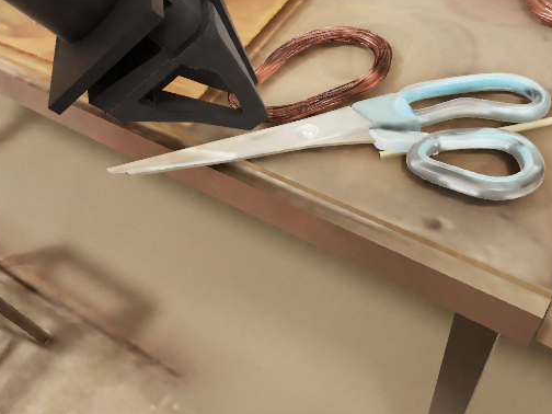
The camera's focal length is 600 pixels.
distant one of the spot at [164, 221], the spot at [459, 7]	the spot at [164, 221]
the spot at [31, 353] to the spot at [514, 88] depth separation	86.2 centimeters
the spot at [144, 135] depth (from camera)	39.5 centimeters
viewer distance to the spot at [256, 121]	31.5 centimeters
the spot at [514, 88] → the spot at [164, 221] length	109.9 centimeters
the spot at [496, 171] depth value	33.4 centimeters
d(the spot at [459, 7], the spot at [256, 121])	19.7 centimeters
